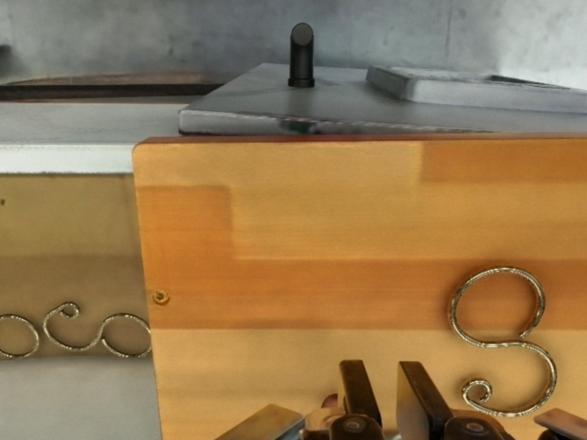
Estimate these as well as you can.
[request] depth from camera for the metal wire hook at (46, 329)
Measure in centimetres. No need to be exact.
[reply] 33 centimetres
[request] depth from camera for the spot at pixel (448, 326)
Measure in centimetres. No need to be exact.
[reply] 21 centimetres
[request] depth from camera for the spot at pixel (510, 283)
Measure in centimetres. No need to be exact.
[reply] 20 centimetres
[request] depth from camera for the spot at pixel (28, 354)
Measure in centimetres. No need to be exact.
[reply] 34 centimetres
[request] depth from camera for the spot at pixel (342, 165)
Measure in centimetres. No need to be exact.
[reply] 19 centimetres
